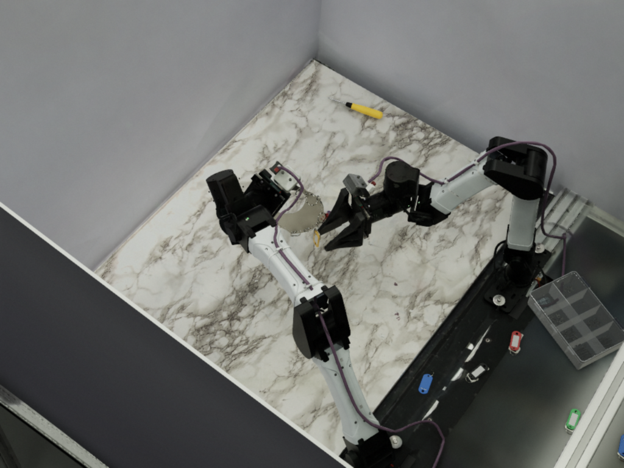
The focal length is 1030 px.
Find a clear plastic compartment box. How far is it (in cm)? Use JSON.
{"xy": [592, 325], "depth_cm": 228.0}
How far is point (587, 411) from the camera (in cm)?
112.1
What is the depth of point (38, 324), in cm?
164.7
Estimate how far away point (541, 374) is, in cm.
225.7
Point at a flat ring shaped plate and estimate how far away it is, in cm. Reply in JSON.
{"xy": [311, 206], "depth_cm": 216.0}
